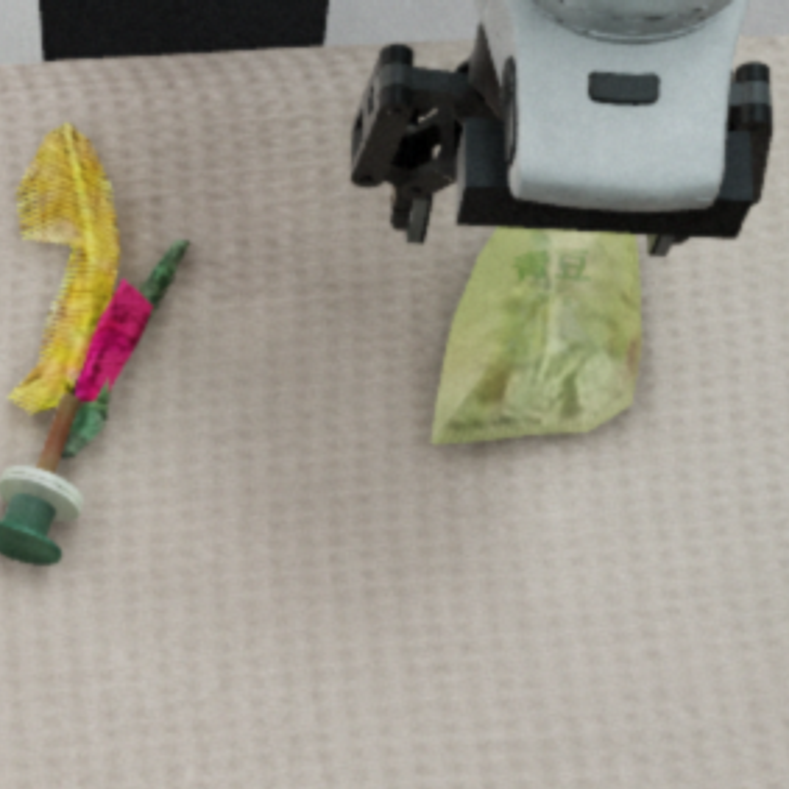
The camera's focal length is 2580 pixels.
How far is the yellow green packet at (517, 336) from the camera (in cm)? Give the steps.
Actual size: about 7.6 cm
Edges: (449, 333), (640, 343)
Size in pixels = sqrt((640 - 449)^2 + (343 - 333)^2) = 191 px
Depth = focal length * actual size / size in pixels = 2580 * 7.6 / 191 = 102.7 cm
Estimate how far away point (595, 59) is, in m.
0.79
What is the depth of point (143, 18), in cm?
125.7
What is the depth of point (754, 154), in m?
0.91
